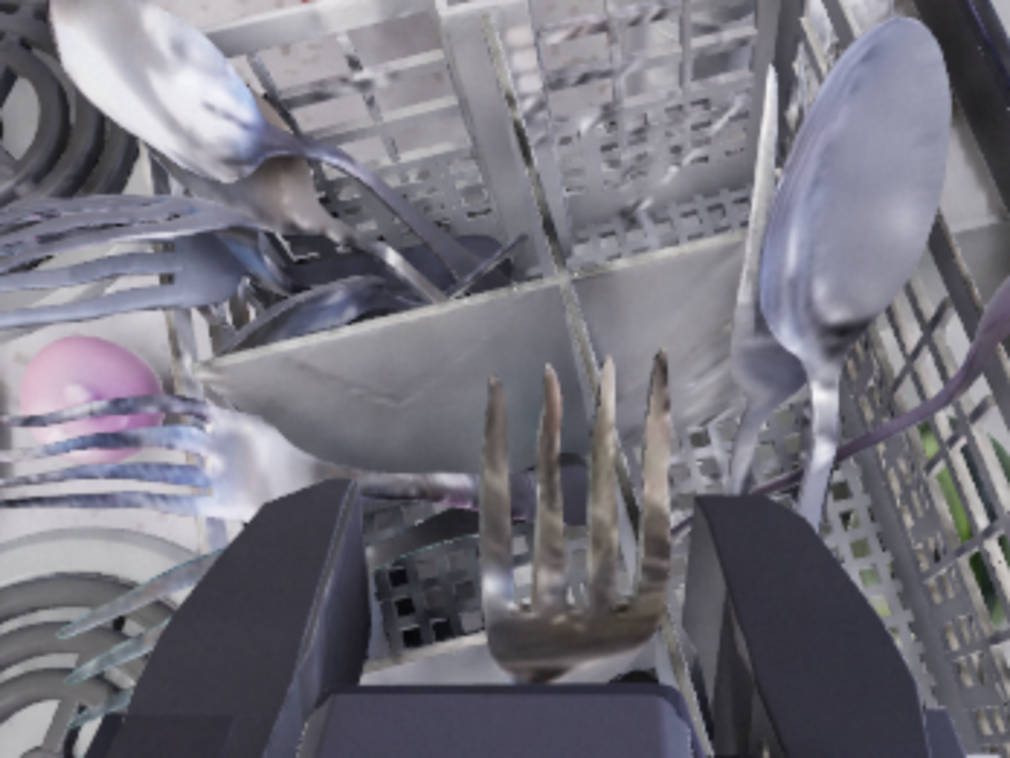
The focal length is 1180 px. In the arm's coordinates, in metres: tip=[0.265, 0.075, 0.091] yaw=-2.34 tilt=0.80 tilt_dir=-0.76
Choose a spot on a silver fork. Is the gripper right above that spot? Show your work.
Silver fork: at (602, 631)
Going straight down, the gripper lands at: (540, 592)
Gap right in the image: about 0.010 m
Gap up in the image: about -0.004 m
Image right, in the arm's axes = (cos(yaw), sin(yaw)) = (cos(-2.34), sin(-2.34)) = (-0.696, -0.718)
Image up, in the arm's axes = (-sin(yaw), cos(yaw)) = (0.718, -0.696)
Move = gap right * image right + gap up * image up = 0.010 * (-0.696, -0.718) + (-0.004) * (0.718, -0.696) = (-0.010, -0.004) m
Target = tip + move = (0.265, 0.075) + (-0.010, -0.004) = (0.255, 0.071) m
Distance to move = sqrt((-0.010)^2 + (-0.004)^2) = 0.011 m
Lined up (within 0.02 m)? 0.011 < 0.02, so yes
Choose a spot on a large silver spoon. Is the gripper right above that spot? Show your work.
Large silver spoon: at (195, 129)
Going straight down, the gripper lands at: (540, 592)
Gap right in the image: about -0.067 m
Gap up in the image: about 0.089 m
Image right, in the arm's axes = (cos(yaw), sin(yaw)) = (cos(-2.34), sin(-2.34)) = (-0.696, -0.718)
Image up, in the arm's axes = (-sin(yaw), cos(yaw)) = (0.718, -0.696)
Move = gap right * image right + gap up * image up = -0.067 * (-0.696, -0.718) + 0.089 * (0.718, -0.696) = (0.111, -0.014) m
Target = tip + move = (0.265, 0.075) + (0.111, -0.014) = (0.376, 0.061) m
Distance to move = sqrt(0.111^2 + (-0.014)^2) = 0.112 m
Lined up (within 0.02 m)? 0.112 >= 0.02, so no
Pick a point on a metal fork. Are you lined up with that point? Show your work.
Metal fork: at (134, 213)
Going straight down, the gripper lands at: (540, 592)
Gap right in the image: about -0.063 m
Gap up in the image: about 0.057 m
Image right, in the arm's axes = (cos(yaw), sin(yaw)) = (cos(-2.34), sin(-2.34)) = (-0.696, -0.718)
Image up, in the arm's axes = (-sin(yaw), cos(yaw)) = (0.718, -0.696)
Move = gap right * image right + gap up * image up = -0.063 * (-0.696, -0.718) + 0.057 * (0.718, -0.696) = (0.085, 0.006) m
Target = tip + move = (0.265, 0.075) + (0.085, 0.006) = (0.350, 0.081) m
Distance to move = sqrt(0.085^2 + 0.006^2) = 0.085 m
Lined up (within 0.02 m)? 0.085 >= 0.02, so no
